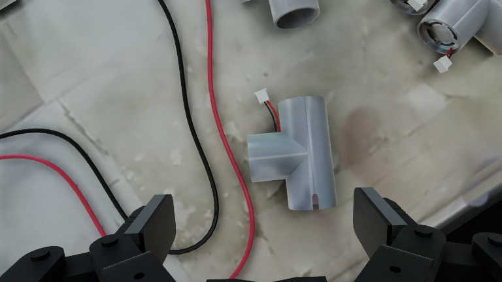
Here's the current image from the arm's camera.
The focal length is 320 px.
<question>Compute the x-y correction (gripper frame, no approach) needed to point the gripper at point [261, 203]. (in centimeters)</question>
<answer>The in-plane displacement from the gripper axis to point [261, 203] amounts to 0.1 centimeters to the right and 3.6 centimeters down.</answer>
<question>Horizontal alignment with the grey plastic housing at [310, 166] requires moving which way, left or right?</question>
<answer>I'd say right.</answer>
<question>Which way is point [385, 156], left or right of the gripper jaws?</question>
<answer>Right, no doubt.</answer>
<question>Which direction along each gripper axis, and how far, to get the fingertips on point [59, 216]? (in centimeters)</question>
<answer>Shift 15.3 centimeters to the left, 4.8 centimeters down and 8.3 centimeters forward.</answer>
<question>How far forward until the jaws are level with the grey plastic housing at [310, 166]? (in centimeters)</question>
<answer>It's 5.7 centimeters.</answer>
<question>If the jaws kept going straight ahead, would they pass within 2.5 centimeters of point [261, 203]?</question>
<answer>Nope.</answer>
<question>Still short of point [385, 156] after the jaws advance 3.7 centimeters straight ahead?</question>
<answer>Yep.</answer>
